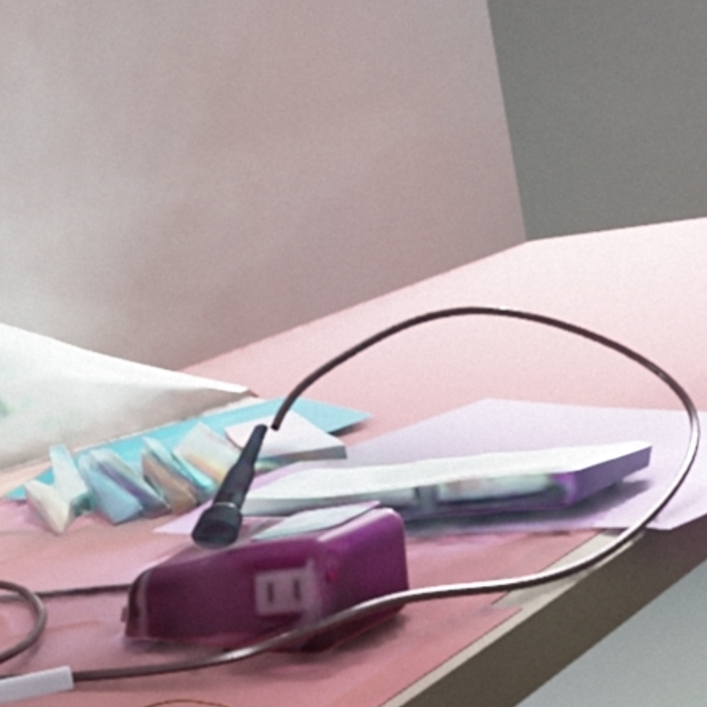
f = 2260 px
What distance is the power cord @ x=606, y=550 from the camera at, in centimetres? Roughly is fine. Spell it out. Eighty-two centimetres.
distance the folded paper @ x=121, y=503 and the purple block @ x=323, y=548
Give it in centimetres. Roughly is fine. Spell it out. Thirty-four centimetres.
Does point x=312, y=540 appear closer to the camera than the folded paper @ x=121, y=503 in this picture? Yes.
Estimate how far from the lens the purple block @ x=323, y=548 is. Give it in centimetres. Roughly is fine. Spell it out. Seventy-six centimetres.
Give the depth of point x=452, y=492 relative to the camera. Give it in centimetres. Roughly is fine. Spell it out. Ninety-two centimetres.
